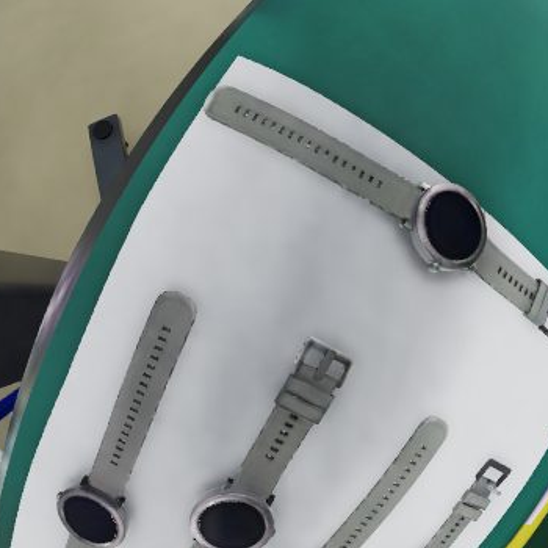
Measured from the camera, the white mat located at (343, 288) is 17.4 centimetres away.
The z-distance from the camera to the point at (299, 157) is 17.4 centimetres.
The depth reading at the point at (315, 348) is 16.9 centimetres.
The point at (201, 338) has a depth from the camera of 16.9 centimetres.
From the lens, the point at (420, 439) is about 16.9 centimetres away.
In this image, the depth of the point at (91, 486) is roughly 15.3 centimetres.
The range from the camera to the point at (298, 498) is 16.6 centimetres.
